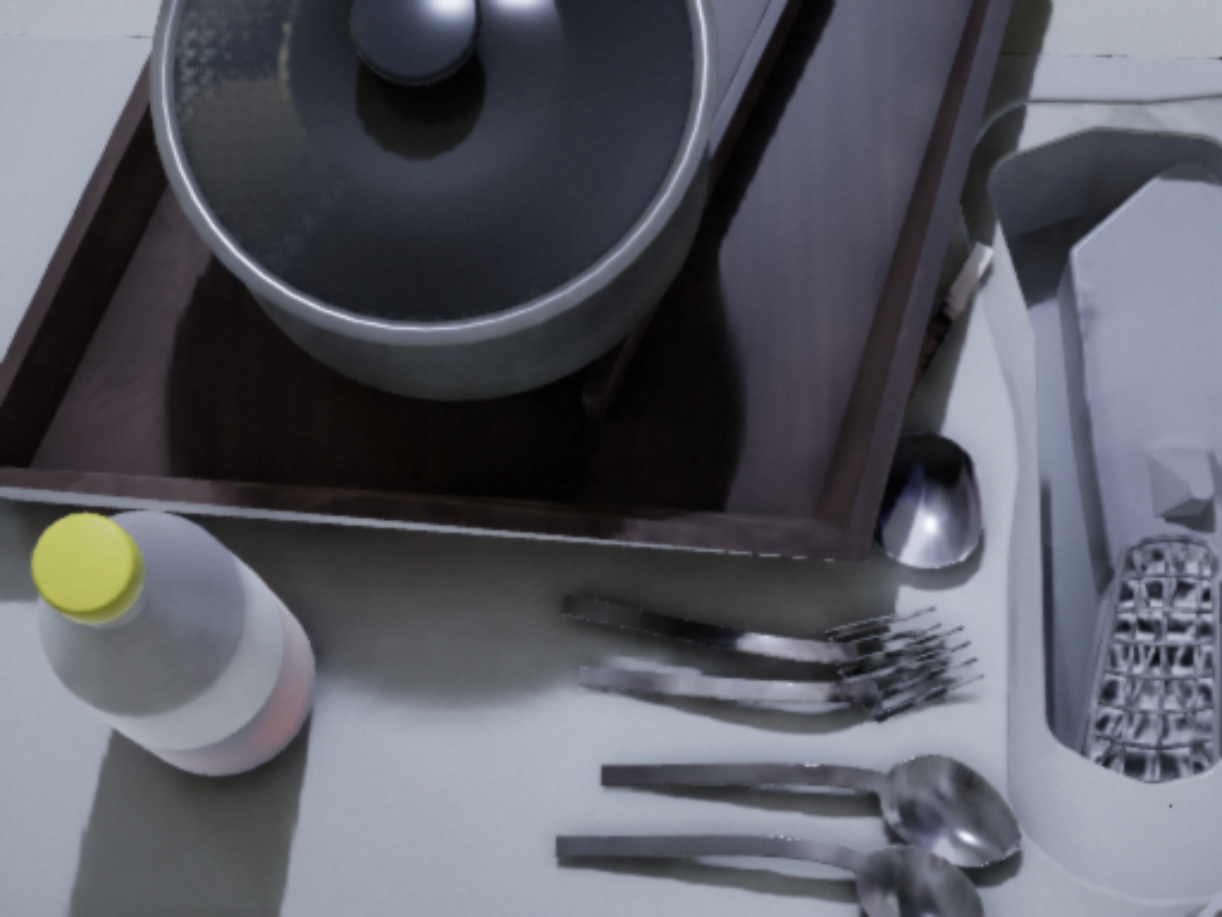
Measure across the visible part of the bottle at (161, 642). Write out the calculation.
Physical size ≈ 6.8 cm
Opposite edges: (101, 716), (234, 556)
Size in the image = √((234 − 101)² + (716 − 556)²) = 208 px
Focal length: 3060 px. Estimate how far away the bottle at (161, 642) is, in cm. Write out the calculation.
Distance = focal length × physical size ÷ size in the image = 3060 × 6.8 ÷ 208 = 100.0 cm
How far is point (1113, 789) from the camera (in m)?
1.153
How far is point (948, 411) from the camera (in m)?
1.184
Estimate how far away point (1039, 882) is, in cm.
114.3
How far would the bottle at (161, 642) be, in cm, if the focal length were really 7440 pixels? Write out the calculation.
Distance = focal length × physical size ÷ size in the image = 7440 × 6.8 ÷ 208 = 243.2 cm
